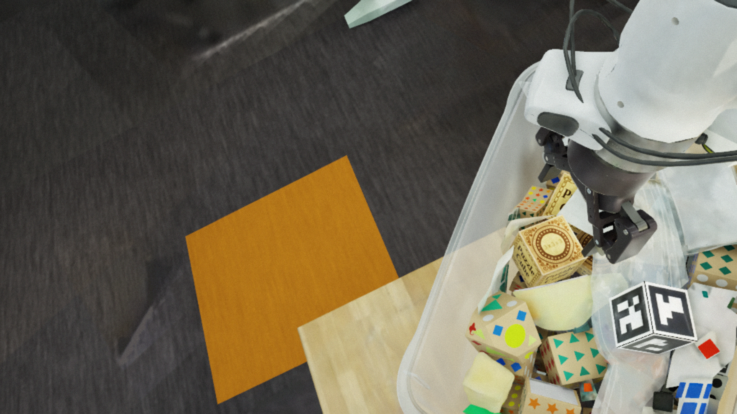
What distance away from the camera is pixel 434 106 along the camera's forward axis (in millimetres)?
2122

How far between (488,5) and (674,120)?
6.373ft

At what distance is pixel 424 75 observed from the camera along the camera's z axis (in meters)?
2.204

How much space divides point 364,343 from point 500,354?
0.281 metres

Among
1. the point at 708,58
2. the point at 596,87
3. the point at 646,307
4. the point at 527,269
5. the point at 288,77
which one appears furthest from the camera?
the point at 288,77

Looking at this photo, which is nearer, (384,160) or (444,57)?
(384,160)

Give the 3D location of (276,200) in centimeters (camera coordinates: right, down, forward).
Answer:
(-30.0, -2.2, 213.9)

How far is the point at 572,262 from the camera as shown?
28.79 inches

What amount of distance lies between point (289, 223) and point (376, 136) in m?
0.401

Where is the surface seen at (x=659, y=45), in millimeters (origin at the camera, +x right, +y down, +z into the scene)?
(180, -100, 405)

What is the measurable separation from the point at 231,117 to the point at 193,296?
71.1 centimetres

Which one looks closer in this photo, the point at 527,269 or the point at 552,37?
the point at 527,269

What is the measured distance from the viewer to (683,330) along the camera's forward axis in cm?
65.4

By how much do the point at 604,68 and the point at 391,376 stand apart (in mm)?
586

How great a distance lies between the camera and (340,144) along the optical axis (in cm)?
217.2

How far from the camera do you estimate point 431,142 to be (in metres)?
2.052

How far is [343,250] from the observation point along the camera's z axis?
1954mm

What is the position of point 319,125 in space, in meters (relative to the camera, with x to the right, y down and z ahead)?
(-0.167, -0.280, 2.248)

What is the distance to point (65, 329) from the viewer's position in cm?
215.9

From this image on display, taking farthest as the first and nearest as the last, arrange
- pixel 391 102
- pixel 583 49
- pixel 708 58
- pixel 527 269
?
pixel 391 102
pixel 583 49
pixel 527 269
pixel 708 58

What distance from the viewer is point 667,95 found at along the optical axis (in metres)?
0.426

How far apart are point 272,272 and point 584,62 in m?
1.586

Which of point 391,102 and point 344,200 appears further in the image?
point 391,102
